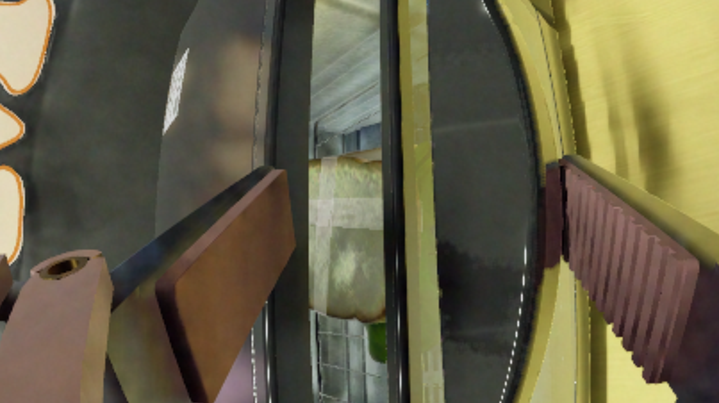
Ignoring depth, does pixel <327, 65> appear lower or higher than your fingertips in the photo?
higher
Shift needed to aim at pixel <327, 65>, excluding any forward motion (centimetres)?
left 5.4 centimetres; up 2.8 centimetres
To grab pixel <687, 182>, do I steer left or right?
right
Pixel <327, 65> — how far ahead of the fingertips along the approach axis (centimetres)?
19.2 centimetres
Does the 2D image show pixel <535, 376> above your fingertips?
no
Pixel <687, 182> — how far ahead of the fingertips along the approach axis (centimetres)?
11.0 centimetres
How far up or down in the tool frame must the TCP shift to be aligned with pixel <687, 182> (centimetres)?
down 2.5 centimetres
